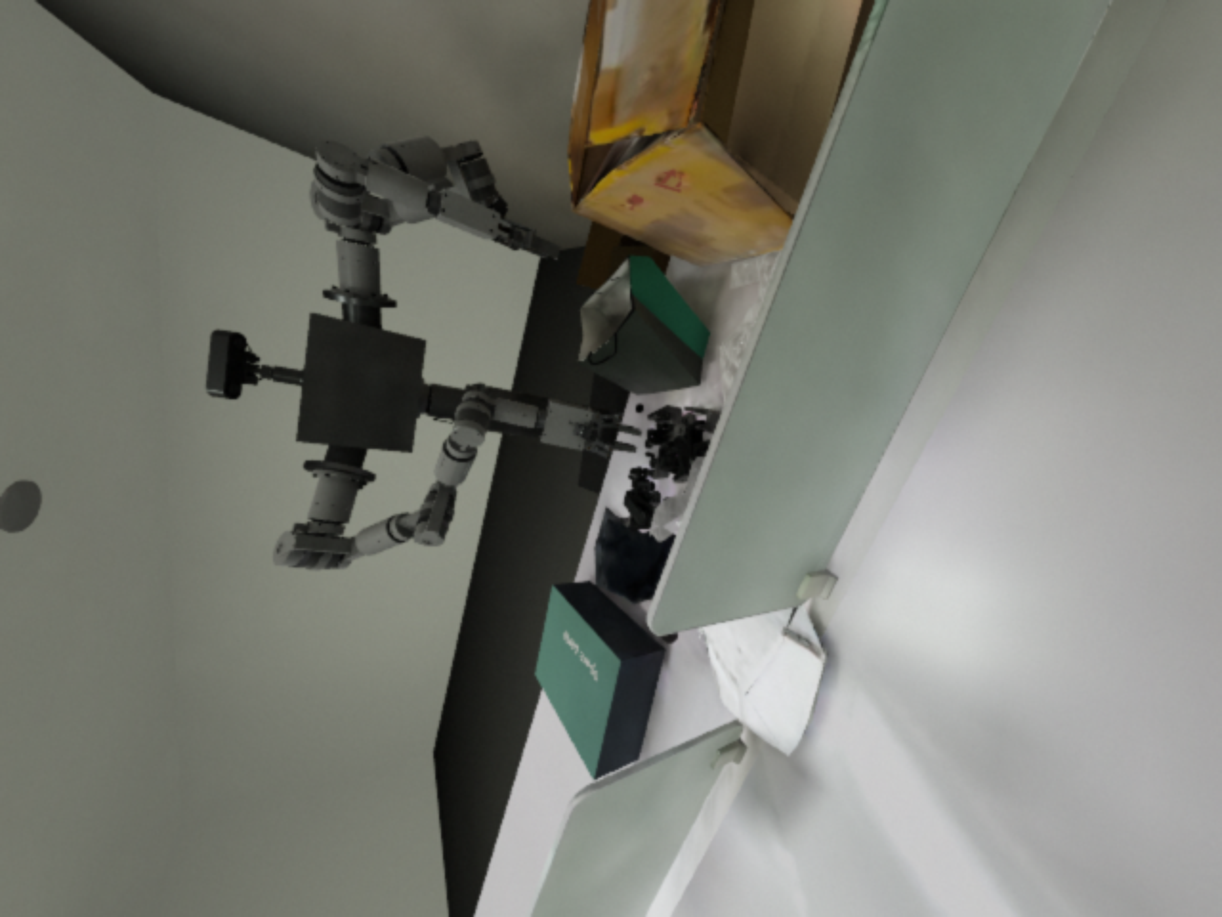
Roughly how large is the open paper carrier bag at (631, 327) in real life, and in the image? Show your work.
Actual size ≈ 27.2 cm
Edges: (594, 292), (693, 385)
Size in pixels = √((693 − 594)² + (385 − 292)²) = 136 px
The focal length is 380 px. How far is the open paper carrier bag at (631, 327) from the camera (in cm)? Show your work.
Depth = focal length × actual size / size in pixels = 380 × 27.2 / 136 = 76.0 cm
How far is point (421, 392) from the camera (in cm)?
109.3
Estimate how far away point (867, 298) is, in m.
0.349
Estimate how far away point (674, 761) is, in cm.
53.0
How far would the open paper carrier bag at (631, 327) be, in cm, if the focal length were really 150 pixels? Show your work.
Depth = focal length × actual size / size in pixels = 150 × 27.2 / 136 = 30.0 cm
